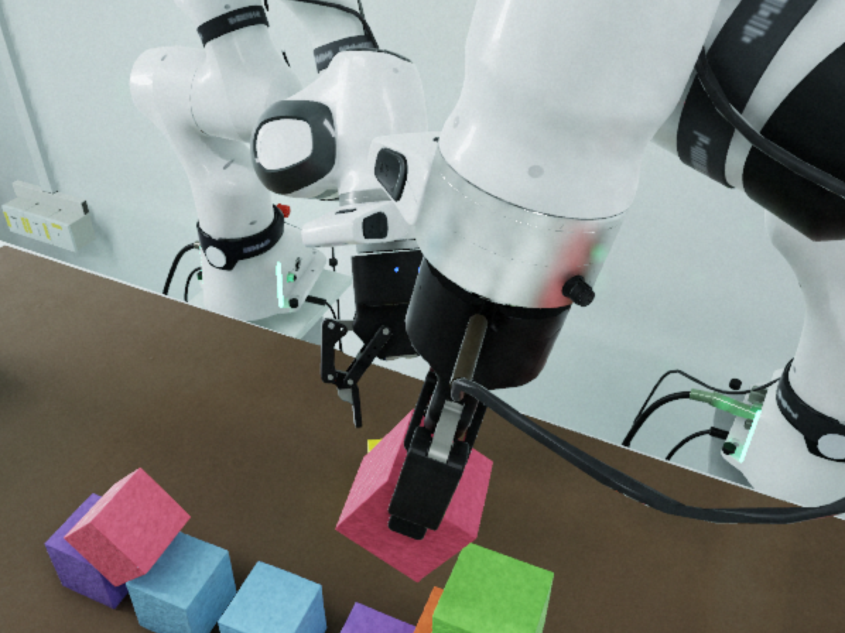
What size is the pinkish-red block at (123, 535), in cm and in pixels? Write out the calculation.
Real size ≈ 8.4 cm
Endpoints: (94, 566), (165, 491)
Size in pixels = √((165 - 94)² + (566 - 491)²) = 103 px
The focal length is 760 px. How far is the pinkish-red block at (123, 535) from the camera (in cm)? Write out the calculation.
Depth = focal length · real size / size in pixels = 760 · 8.4 / 103 = 62.0 cm
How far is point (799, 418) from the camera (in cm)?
81.9
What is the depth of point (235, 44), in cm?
93.6
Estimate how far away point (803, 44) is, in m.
0.286
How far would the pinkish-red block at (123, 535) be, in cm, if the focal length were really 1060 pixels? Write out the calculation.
Depth = focal length · real size / size in pixels = 1060 · 8.4 / 103 = 86.4 cm
